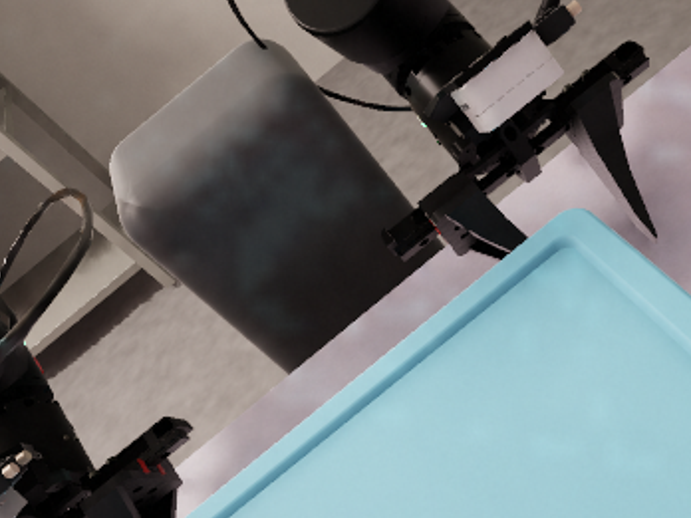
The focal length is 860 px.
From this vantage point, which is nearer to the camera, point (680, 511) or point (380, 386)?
point (680, 511)

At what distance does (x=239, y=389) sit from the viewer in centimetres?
187.7

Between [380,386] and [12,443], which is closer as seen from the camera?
[380,386]

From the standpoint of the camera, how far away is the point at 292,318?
2.328 feet

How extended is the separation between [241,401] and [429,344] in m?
1.540

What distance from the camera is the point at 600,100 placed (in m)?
0.424

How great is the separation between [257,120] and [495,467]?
1.271 ft

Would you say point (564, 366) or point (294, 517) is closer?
point (564, 366)

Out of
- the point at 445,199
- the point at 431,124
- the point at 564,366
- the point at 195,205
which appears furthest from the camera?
the point at 195,205

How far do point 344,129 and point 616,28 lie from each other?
4.794 feet

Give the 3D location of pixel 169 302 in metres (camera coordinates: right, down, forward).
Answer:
(-0.451, 0.115, 2.286)

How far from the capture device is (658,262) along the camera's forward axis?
1.461 ft

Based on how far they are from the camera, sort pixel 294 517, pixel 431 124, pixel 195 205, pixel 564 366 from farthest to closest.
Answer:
pixel 195 205 > pixel 431 124 > pixel 294 517 > pixel 564 366

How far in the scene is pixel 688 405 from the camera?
0.267 meters

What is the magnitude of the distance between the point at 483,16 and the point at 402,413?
2.105m

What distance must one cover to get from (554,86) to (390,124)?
18.62 inches

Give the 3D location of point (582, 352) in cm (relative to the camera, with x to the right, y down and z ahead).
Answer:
(8.7, 3.4, 30.6)

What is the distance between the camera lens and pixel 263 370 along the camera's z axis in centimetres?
187.2

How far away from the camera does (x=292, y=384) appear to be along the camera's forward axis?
561 millimetres

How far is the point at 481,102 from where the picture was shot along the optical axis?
0.370m

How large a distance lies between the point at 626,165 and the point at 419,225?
0.113m

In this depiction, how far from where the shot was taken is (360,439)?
0.345 metres

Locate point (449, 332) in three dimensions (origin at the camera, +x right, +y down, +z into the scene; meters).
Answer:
(0.043, 0.030, 0.351)
